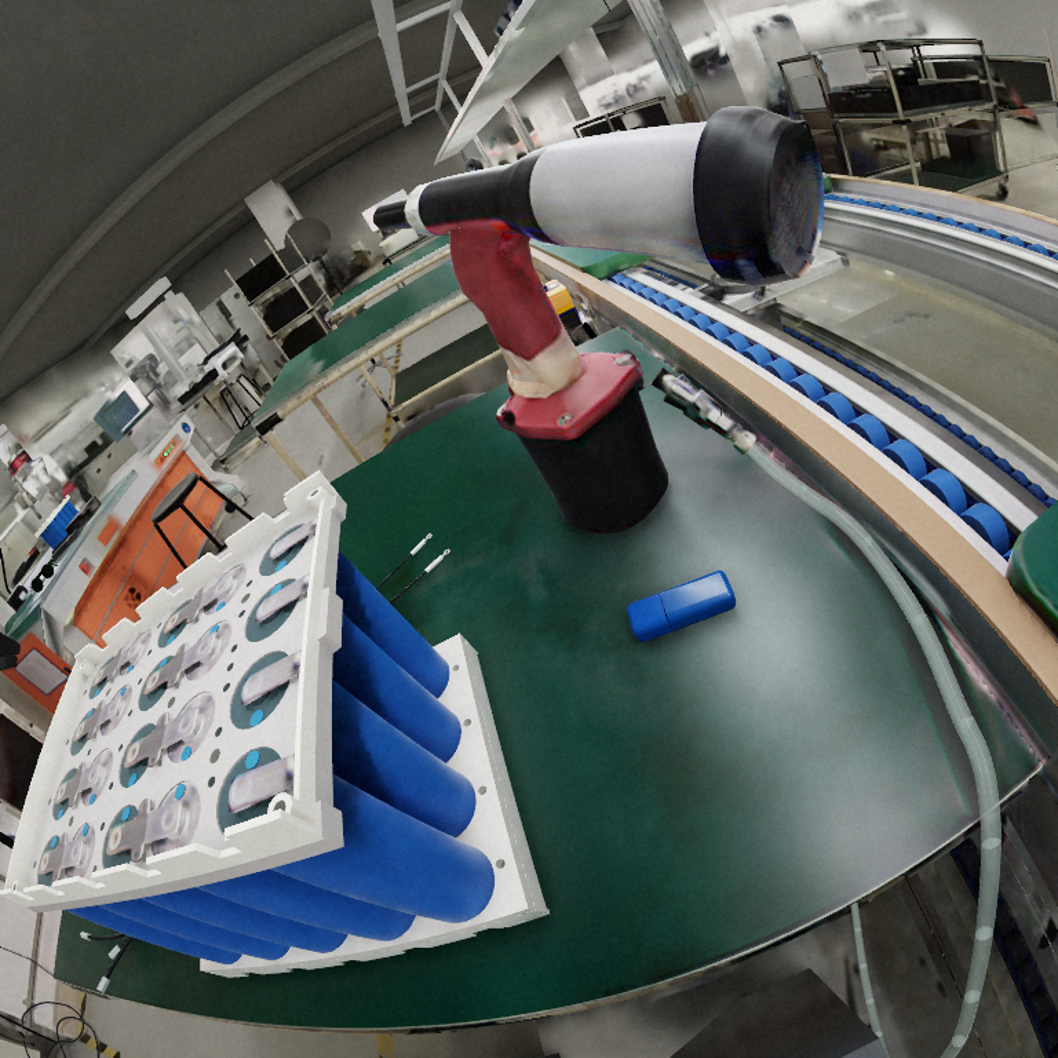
Prompt: The blue rounded block at <696, 605>: how long?
Response: The overall length of the blue rounded block at <696, 605> works out to 38 millimeters.

